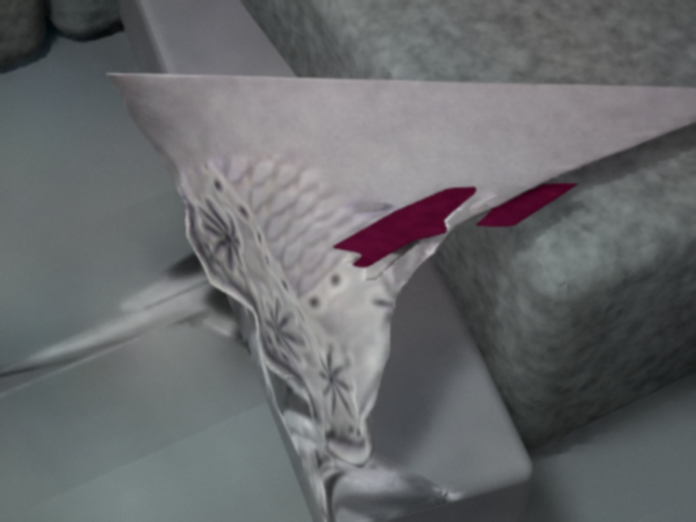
Is distance camera to the patterned cloth seen at (392,140) smaller than 1 m? (Y/N)
N
What's the length of the vector from the patterned cloth seen at (392,140) to the point at (165,148)? Roughly is fine. Reply in plain English.
Around 0.3 m.
How far away does the point at (165,148) sit from the point where this was shot? Roughly is fine. Reply in plain English.
2.4 m, roughly.
Tell me the distance from the viewpoint to the point at (621,68). Roughly is fine. Reply in plain English.
Approximately 2.4 m.
I'd like the distance from the camera to the point at (375,55). Roughly is fine. Reply in plain English.
Roughly 2.5 m from the viewpoint.
